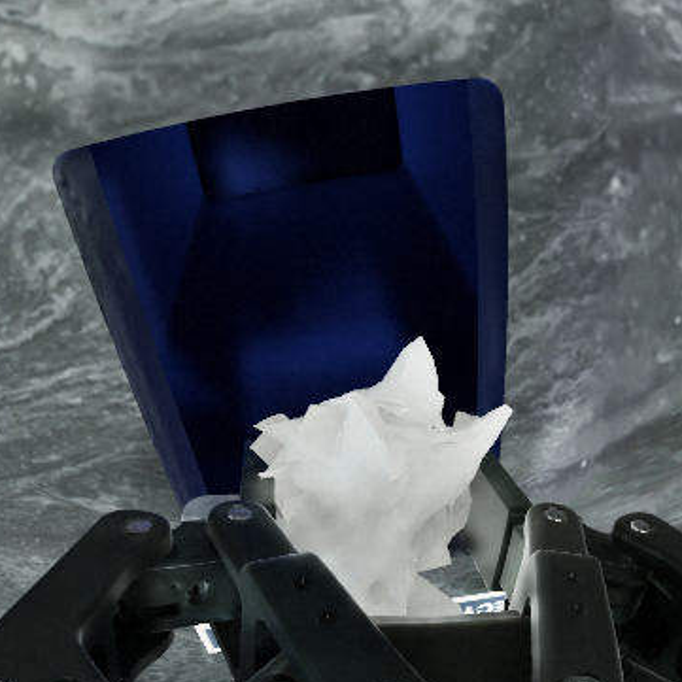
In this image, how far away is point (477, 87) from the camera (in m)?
0.196

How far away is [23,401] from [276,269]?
548mm

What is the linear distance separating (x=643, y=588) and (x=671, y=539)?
13 millimetres

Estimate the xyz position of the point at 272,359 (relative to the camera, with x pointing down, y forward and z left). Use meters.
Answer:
(0.018, 0.604, 0.064)

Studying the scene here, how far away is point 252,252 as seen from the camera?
2.625 ft

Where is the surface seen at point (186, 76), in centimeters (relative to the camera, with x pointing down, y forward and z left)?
(-7.2, 16.1, 4.0)

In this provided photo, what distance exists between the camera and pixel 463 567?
0.293 m

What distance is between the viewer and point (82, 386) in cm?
21.6

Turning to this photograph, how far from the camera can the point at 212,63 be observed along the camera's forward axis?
160mm

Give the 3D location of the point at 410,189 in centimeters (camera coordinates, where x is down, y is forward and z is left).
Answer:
(-21.2, 88.9, -10.1)

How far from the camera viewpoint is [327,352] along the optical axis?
603 millimetres

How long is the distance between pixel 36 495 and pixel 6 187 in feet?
0.456

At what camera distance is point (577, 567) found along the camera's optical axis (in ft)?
0.316

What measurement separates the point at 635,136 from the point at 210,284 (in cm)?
61.5

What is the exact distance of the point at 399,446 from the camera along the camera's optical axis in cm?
13.0

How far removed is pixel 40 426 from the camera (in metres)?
0.225
